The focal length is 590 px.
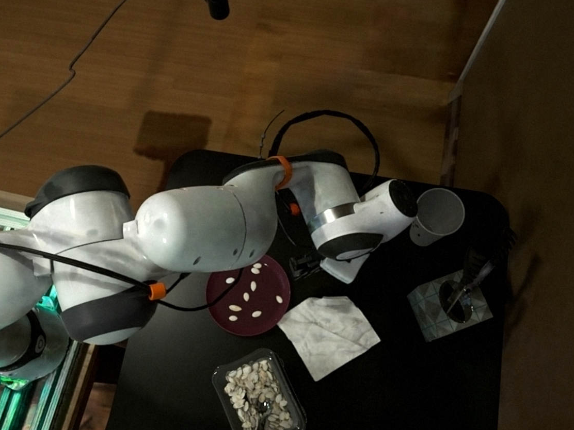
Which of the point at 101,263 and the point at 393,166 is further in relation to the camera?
the point at 393,166

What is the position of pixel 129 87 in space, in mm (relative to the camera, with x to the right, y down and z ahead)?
(-604, -487, 2252)

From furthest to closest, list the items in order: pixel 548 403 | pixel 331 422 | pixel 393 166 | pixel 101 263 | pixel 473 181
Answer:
pixel 393 166 → pixel 473 181 → pixel 331 422 → pixel 548 403 → pixel 101 263

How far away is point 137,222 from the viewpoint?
68.6 cm

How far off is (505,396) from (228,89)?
150.5 centimetres

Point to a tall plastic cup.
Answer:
(439, 205)

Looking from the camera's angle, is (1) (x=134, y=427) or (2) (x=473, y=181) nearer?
(1) (x=134, y=427)

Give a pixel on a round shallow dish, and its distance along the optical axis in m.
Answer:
(273, 284), 1.305 m

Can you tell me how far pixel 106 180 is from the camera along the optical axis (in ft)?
2.31

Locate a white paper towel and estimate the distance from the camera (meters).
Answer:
(331, 321), 1.273 meters

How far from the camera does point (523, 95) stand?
140.0cm

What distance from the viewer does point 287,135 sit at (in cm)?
218.5

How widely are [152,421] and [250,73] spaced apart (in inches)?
56.50

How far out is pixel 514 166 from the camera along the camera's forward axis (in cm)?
137.6

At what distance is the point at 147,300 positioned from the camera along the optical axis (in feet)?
2.23

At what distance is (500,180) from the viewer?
4.833 feet

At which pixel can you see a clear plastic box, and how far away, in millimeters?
[248,359], 1194 millimeters

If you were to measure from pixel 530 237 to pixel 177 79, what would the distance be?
59.70 inches

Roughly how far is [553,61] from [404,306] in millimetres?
606

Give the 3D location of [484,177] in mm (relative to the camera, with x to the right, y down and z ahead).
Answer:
(547, -105, 1629)

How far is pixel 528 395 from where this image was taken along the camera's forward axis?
107.8 cm
